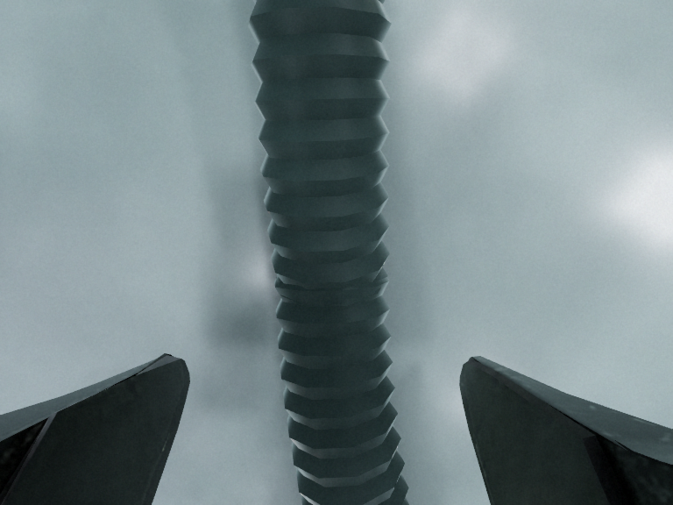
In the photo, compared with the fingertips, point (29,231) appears higher.
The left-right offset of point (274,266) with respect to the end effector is 14 millimeters left.
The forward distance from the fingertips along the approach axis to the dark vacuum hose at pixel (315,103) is 25 millimeters.
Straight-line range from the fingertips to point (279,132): 59 millimeters.
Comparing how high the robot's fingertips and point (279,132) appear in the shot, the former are lower.
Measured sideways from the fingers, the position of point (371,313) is 15 millimeters right.
